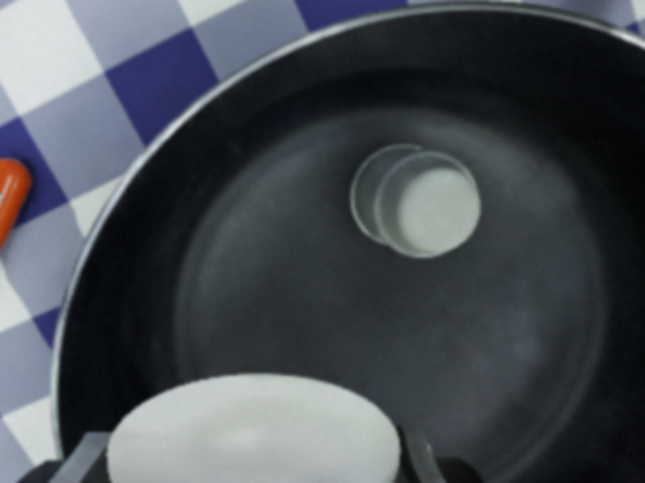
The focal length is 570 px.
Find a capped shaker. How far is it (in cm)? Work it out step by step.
Location: (400, 181)
Edges: (398, 251), (432, 150)
Apparent size = sqrt((432 - 398)^2 + (251 - 150)^2) = 107 px
True size ≈ 3.8 cm
Depth = focal length * true size / apparent size = 570 * 3.8 / 107 = 20.2 cm
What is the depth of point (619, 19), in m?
0.25
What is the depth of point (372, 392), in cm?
29.0
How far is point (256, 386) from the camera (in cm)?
10.8
